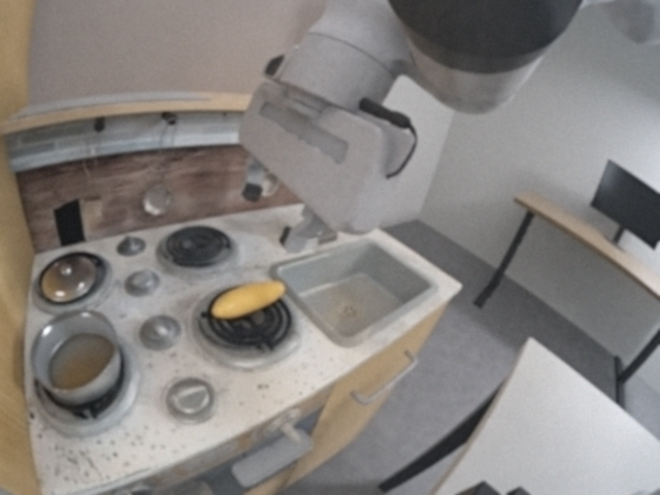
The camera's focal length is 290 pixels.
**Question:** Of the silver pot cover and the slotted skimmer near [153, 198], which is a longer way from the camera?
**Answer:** The slotted skimmer.

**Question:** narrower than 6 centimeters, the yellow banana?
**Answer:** Yes.

